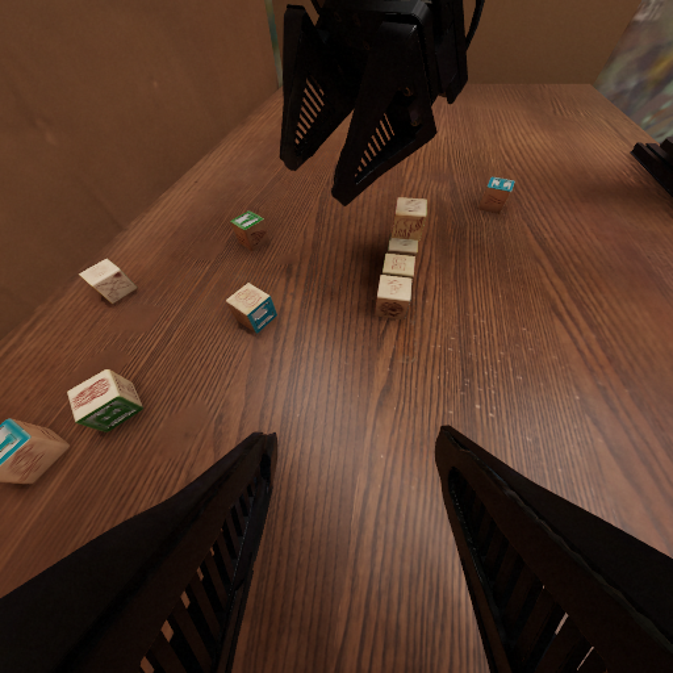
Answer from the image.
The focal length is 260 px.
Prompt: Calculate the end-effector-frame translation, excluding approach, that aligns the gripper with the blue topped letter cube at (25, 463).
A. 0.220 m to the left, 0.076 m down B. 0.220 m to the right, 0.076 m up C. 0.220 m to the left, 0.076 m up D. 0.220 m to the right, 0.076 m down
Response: A

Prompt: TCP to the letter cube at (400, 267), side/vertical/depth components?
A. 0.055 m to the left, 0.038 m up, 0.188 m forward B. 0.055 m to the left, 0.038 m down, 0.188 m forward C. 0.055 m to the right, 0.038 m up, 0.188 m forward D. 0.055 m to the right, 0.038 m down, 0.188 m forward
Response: C

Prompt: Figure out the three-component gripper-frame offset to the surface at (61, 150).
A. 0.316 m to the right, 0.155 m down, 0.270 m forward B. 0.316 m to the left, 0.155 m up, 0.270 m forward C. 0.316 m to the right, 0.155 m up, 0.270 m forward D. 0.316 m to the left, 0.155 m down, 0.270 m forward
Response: B

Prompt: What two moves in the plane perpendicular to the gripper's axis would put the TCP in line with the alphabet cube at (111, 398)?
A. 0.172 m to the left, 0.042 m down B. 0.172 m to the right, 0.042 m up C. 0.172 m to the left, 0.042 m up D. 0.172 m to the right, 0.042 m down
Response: A

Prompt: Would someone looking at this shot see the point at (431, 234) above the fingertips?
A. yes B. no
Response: A

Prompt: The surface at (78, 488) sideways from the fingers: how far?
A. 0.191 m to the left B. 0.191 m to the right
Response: A

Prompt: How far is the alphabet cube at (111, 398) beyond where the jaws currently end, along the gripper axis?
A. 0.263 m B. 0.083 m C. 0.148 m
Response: B

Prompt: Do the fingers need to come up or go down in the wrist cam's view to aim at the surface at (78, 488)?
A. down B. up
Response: A

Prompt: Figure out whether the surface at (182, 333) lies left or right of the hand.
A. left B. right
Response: A

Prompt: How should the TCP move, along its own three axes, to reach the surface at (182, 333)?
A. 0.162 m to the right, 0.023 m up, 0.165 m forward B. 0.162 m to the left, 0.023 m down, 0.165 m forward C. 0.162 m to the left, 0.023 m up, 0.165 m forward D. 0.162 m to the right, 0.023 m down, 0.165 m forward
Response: B

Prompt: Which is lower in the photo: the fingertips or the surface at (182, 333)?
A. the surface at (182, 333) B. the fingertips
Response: B

